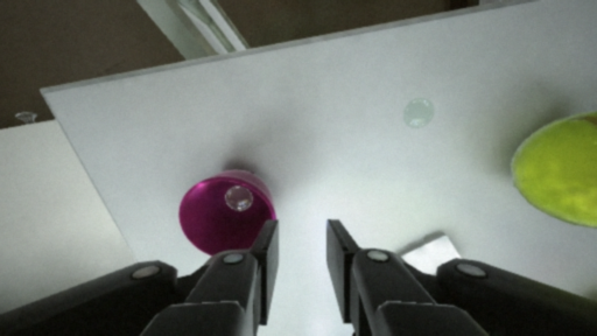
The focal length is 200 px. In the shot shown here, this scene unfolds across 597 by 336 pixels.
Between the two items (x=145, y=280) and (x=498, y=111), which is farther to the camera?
(x=498, y=111)

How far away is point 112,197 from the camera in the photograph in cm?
15.5

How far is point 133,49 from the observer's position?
1064 mm

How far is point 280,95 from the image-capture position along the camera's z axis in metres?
0.130

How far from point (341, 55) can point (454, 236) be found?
0.169 meters

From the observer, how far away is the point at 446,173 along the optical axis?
14.9 cm

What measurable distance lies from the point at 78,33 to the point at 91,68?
0.533 ft

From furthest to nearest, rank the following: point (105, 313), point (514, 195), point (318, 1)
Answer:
point (318, 1), point (514, 195), point (105, 313)

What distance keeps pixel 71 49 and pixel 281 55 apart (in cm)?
160.9

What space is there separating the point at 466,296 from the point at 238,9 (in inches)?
51.45

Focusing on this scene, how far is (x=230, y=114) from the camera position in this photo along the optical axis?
0.441 ft

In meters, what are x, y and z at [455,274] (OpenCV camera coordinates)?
(0.034, 0.023, 0.043)

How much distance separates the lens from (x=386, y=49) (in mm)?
122

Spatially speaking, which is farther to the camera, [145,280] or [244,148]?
[244,148]

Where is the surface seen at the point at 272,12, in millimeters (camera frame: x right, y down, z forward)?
(-131, -779, 1011)

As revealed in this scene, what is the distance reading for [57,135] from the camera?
35.0cm

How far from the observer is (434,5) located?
1005mm
